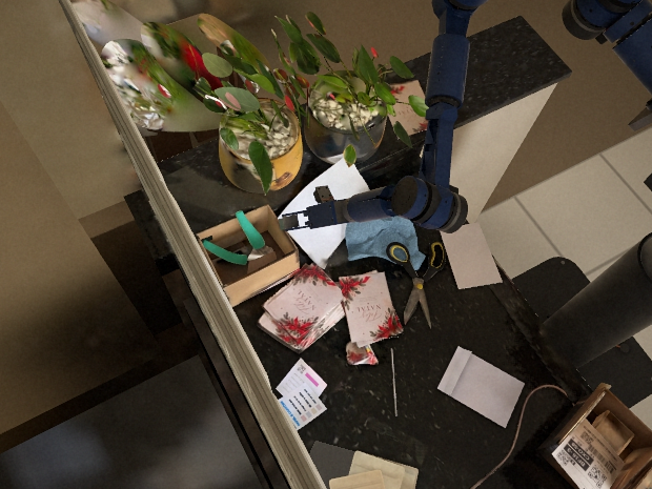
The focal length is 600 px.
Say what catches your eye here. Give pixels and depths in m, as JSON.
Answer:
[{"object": "yellow pot", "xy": [267, 130], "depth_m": 1.205}, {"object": "potted plant", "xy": [342, 101], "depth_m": 1.242}, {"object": "white folded paper sheet", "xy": [482, 380], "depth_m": 1.212}, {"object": "shipping label", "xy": [596, 473], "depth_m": 1.035}]

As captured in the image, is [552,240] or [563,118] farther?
[563,118]

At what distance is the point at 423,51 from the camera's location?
9.147 ft

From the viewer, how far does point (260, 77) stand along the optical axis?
1002 mm

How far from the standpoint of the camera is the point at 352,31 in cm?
281.7

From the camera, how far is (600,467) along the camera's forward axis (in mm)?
1048

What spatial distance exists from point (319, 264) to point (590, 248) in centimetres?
150.9

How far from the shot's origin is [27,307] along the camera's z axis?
55.14 inches

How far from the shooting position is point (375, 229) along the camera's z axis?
4.313 ft

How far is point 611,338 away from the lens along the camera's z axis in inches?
57.45

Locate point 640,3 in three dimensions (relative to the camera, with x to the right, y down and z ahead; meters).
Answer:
(0.527, -0.403, 1.004)

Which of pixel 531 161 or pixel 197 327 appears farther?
pixel 531 161

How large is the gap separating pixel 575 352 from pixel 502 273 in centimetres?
45.5

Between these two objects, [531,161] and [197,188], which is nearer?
[197,188]

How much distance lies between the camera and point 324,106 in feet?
4.067

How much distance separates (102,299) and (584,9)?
126.8 cm

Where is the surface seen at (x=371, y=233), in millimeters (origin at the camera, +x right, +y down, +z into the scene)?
(101, -23, 1322)

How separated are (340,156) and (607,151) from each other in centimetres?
178.8
